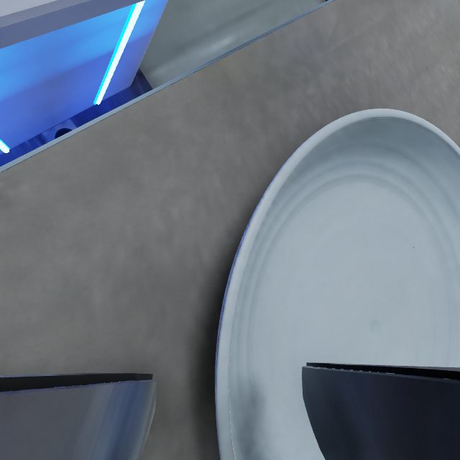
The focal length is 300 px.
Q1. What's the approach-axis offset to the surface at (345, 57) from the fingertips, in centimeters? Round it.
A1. Roughly 6 cm ahead of the tips.

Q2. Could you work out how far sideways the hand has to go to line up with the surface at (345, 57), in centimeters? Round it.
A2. 6 cm to the right.

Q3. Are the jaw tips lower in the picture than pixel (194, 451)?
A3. No.

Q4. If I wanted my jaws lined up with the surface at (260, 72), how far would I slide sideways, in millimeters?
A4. About 13 mm to the right, I think.

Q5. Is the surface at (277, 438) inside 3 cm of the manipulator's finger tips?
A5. no

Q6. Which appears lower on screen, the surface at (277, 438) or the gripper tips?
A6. In the photo, the surface at (277, 438) appears lower than the gripper tips.

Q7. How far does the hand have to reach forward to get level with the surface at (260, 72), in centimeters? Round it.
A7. 4 cm from the fingertips.

